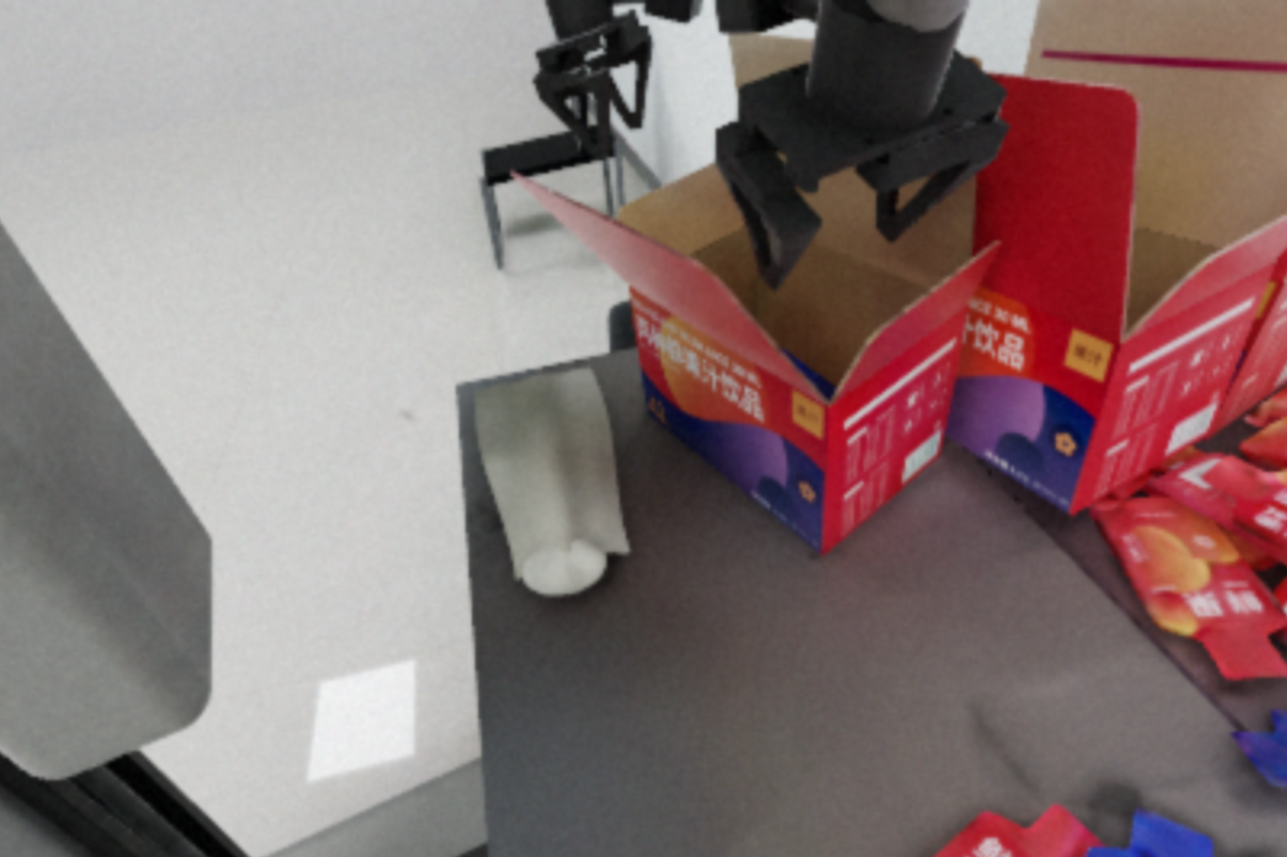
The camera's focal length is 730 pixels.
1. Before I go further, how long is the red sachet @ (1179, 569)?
~0.137 metres
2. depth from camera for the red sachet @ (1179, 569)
~0.452 metres
